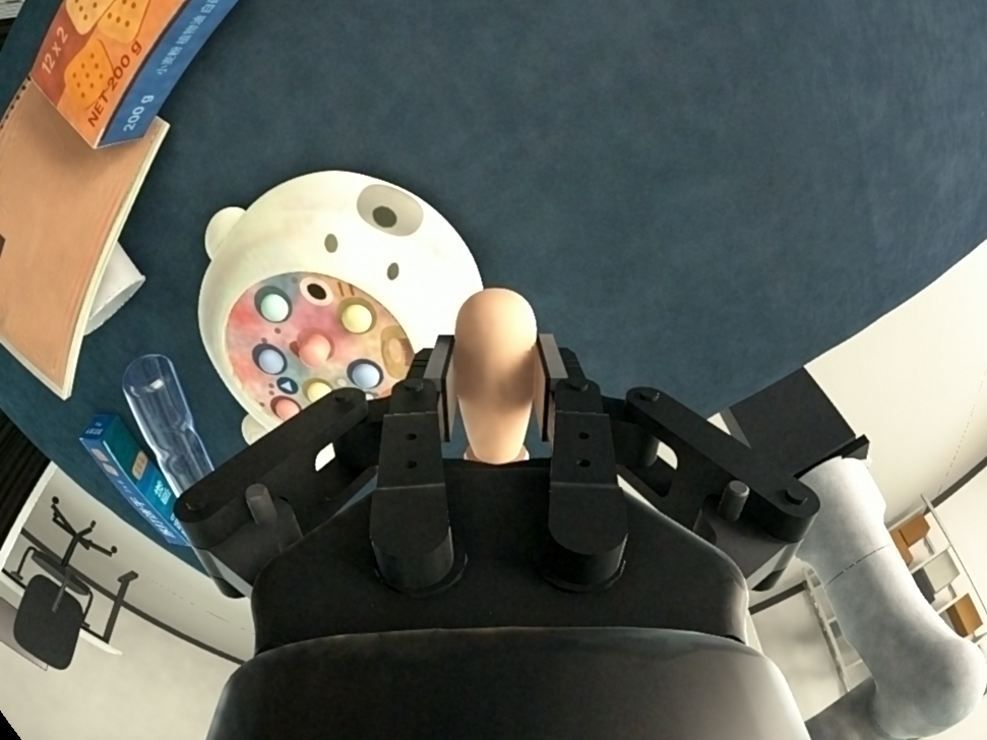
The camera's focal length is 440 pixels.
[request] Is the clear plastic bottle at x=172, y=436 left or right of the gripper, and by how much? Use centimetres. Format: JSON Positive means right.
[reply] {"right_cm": -30.1}
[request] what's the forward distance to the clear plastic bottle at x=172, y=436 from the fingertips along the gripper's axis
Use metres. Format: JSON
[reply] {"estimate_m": 0.125}
